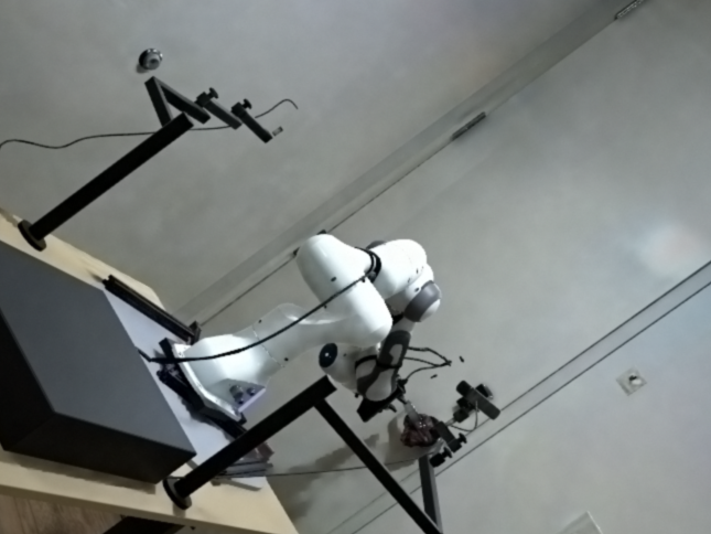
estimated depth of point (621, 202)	3.6 m
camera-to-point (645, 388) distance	3.3 m
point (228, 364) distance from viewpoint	2.5 m
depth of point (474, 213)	3.8 m
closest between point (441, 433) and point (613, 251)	point (441, 433)
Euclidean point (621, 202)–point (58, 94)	1.6 m
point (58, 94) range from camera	3.4 m
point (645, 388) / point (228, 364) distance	1.3 m
